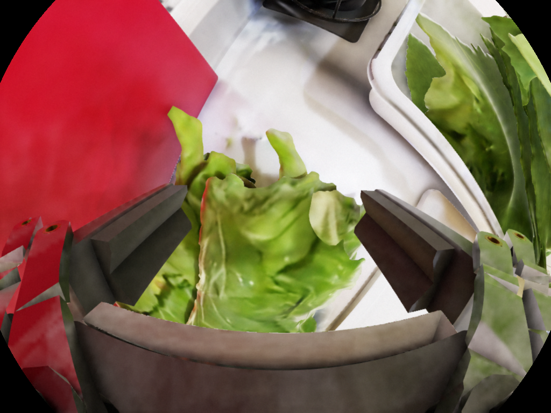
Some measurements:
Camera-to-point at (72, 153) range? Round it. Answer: 6 cm.
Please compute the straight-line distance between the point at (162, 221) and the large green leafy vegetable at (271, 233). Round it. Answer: 5 cm.
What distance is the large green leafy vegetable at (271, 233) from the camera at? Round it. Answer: 10 cm.
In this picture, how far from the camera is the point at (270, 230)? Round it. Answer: 10 cm.
